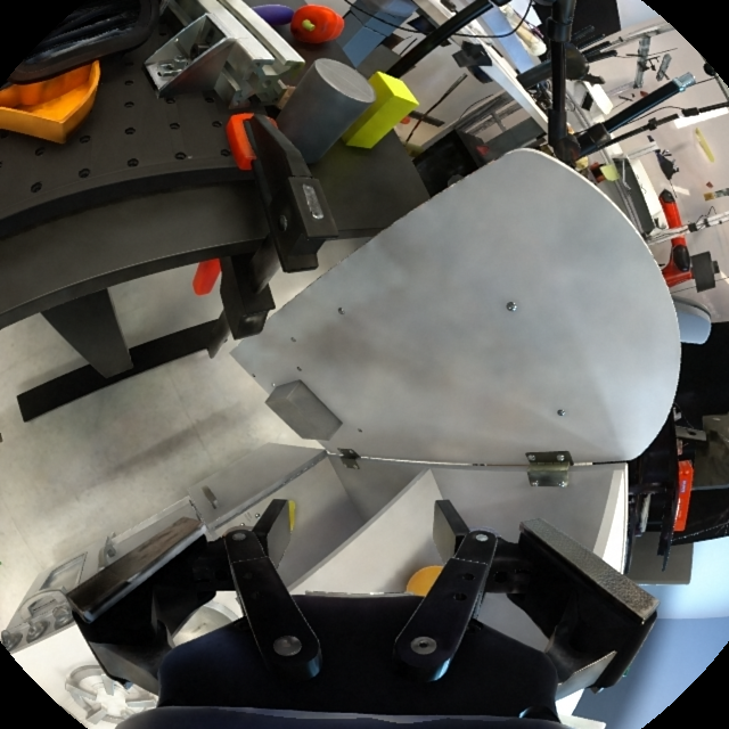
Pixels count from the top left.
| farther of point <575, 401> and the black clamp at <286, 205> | point <575, 401> |
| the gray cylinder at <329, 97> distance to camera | 12.5 cm |
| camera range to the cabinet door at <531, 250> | 14.1 cm |
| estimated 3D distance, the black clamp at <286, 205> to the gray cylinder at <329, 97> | 7.7 cm |
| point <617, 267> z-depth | 11.7 cm |
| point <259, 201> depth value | 15.4 cm |
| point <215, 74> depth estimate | 11.7 cm |
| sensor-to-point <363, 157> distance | 21.7 cm |
